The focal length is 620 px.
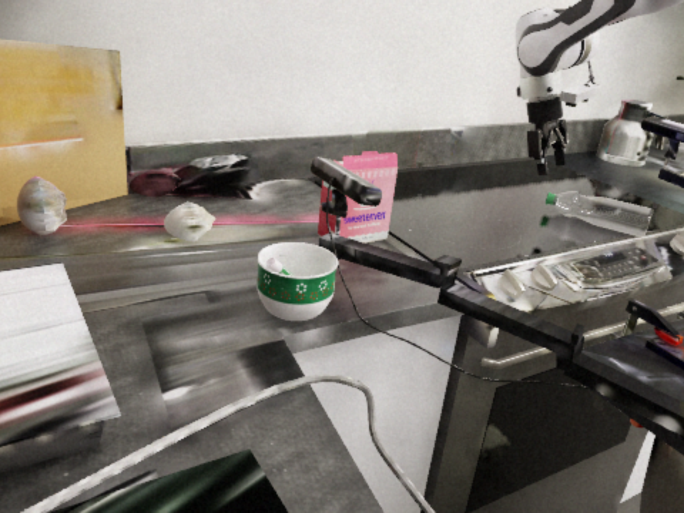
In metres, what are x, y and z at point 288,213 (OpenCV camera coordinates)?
(-0.115, -0.094, 1.339)

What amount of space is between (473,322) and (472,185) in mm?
604

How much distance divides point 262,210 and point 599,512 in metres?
1.325

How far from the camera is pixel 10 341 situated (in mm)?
659

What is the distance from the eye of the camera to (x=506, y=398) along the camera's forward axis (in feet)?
4.214

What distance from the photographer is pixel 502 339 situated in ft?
3.920

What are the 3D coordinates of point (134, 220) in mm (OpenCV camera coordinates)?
(-410, -72, 1226)

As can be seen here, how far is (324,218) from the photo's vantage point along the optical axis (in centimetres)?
121.3

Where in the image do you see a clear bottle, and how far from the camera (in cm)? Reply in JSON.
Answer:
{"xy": [582, 208], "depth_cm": 143.0}

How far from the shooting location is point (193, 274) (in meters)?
1.047

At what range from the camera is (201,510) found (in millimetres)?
452

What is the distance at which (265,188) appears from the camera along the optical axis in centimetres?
146.3

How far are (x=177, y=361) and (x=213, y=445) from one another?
0.168 metres

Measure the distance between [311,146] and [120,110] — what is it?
465 millimetres

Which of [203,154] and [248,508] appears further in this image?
[203,154]

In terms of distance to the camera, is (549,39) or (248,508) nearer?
(248,508)

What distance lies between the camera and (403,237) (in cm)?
126.4

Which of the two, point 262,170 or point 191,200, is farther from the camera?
point 262,170
